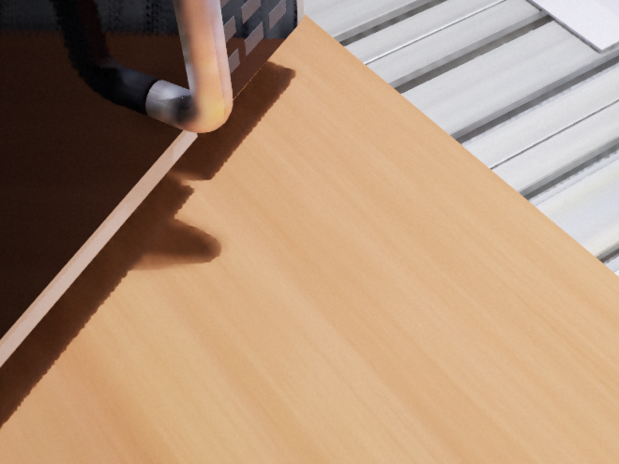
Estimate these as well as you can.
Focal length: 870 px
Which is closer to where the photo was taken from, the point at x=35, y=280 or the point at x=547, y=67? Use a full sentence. In this photo, of the point at x=35, y=280 and the point at x=547, y=67, the one closer to the camera is the point at x=35, y=280.
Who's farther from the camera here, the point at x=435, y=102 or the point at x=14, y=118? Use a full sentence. Looking at the point at x=435, y=102 and the point at x=14, y=118, the one further back is the point at x=435, y=102.
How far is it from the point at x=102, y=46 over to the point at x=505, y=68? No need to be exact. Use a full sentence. A string stretched from the point at x=102, y=46 to the point at x=505, y=68 would measure 9 inches.
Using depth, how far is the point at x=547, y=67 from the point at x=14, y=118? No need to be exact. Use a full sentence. The actual distance between the point at x=547, y=67 and the point at x=14, y=118 is close to 11 inches.
